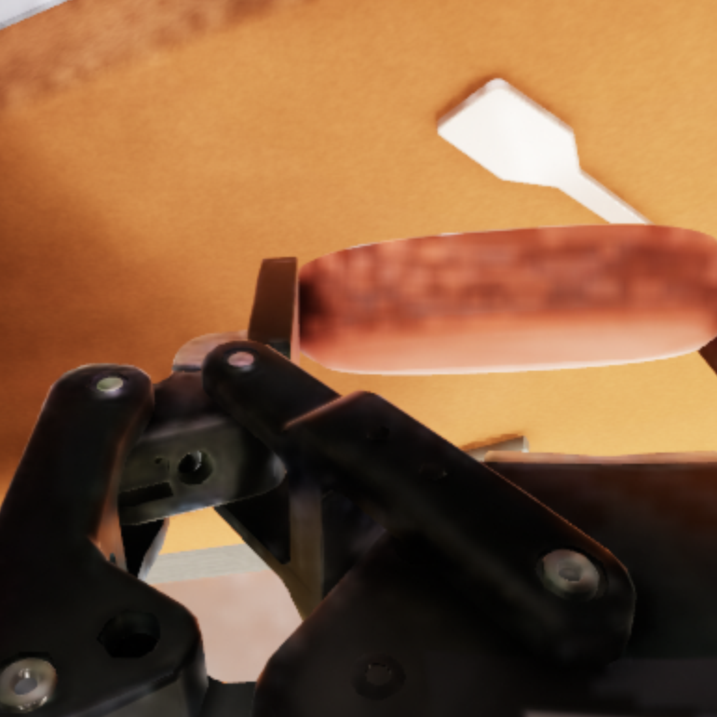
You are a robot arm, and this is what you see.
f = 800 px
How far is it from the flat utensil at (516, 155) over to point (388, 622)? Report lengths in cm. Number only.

16.2

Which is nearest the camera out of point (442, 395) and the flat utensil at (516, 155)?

flat utensil at (516, 155)

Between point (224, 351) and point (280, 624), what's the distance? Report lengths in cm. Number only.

31.9

